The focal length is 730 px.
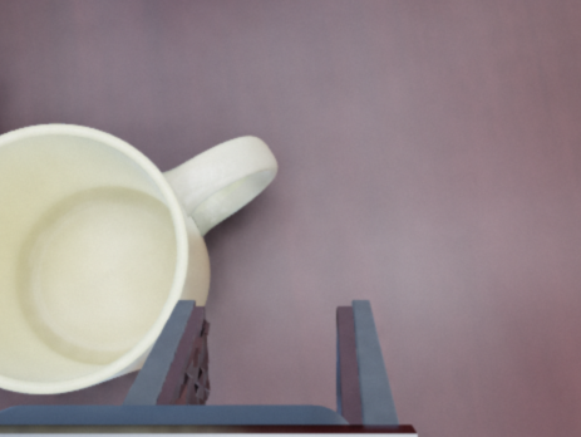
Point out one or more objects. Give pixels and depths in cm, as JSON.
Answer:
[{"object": "pale yellow mug", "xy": [54, 288], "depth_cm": 31.1}]

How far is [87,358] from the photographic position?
30.6 cm

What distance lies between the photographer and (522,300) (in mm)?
325

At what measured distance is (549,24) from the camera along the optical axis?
345 millimetres

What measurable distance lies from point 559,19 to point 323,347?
19.2cm

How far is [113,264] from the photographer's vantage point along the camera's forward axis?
12.31 inches

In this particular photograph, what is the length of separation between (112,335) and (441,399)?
14.2cm

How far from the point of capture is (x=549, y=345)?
0.323 metres

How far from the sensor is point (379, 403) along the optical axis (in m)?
0.111

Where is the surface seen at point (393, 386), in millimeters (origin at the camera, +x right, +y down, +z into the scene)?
(45, 72, 318)

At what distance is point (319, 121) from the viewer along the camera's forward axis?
333 mm

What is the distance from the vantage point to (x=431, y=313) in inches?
12.71

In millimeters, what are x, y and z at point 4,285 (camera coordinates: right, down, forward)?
(-110, 26, 291)

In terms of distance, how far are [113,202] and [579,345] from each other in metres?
0.213
